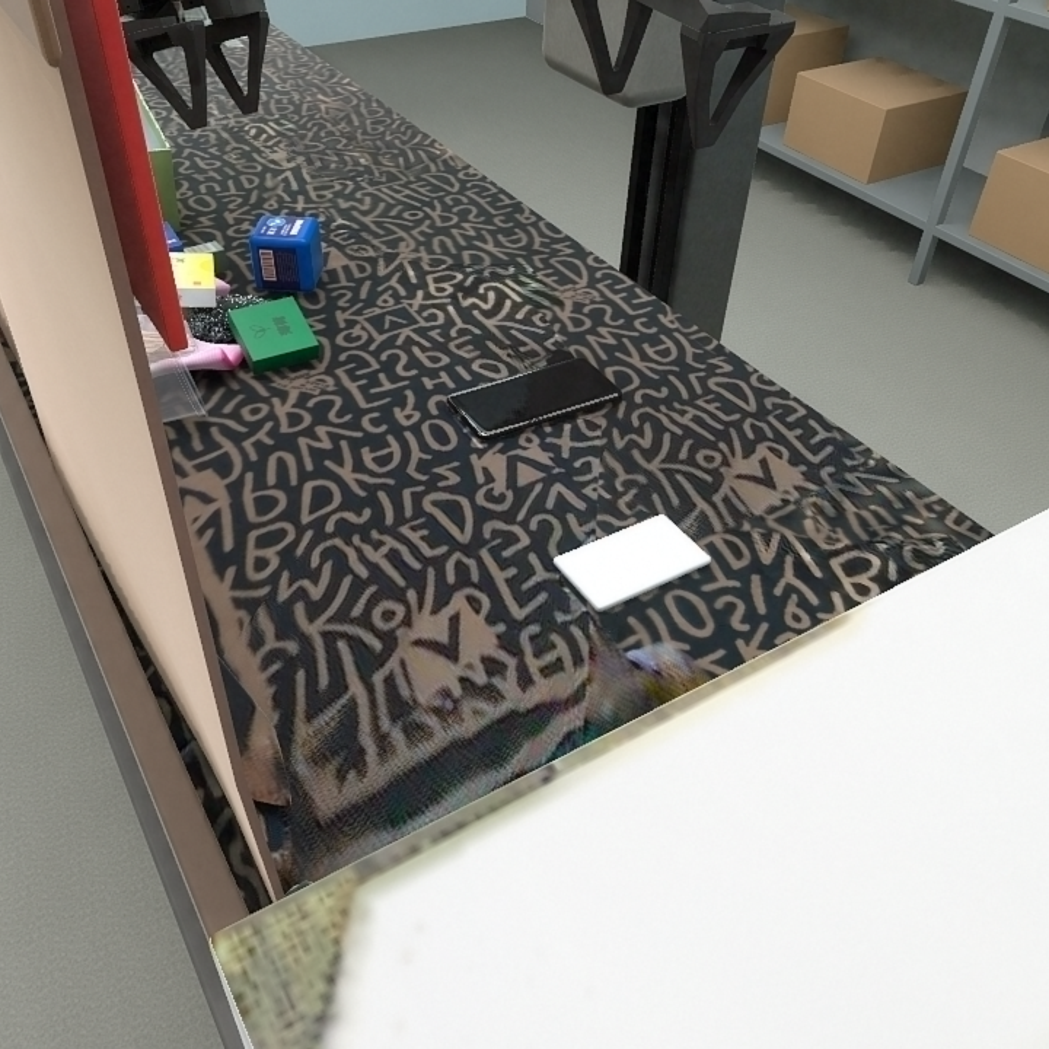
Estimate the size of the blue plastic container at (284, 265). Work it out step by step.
True span ≈ 6.8 cm
Opposite edges: (286, 217), (286, 291)
Span in the image = 291 - 217 = 74 px
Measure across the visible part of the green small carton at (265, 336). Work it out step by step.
True span ≈ 6.1 cm
Opposite edges: (238, 343), (308, 326)
Span in the image = sqrt((308 - 238)^2 + (343 - 326)^2) = 72 px
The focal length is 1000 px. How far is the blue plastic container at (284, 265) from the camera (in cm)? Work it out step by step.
Depth = focal length * true span / span in the image = 1000 * 6.8 / 74 = 91.9 cm
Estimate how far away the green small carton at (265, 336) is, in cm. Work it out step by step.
Depth = focal length * true span / span in the image = 1000 * 6.1 / 72 = 84.7 cm
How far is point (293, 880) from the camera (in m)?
0.500
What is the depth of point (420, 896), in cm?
31.0
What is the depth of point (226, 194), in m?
1.106
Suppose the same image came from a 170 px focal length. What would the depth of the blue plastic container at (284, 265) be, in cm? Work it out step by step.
Depth = focal length * true span / span in the image = 170 * 6.8 / 74 = 15.6 cm
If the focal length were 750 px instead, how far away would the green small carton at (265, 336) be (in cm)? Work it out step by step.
Depth = focal length * true span / span in the image = 750 * 6.1 / 72 = 63.5 cm
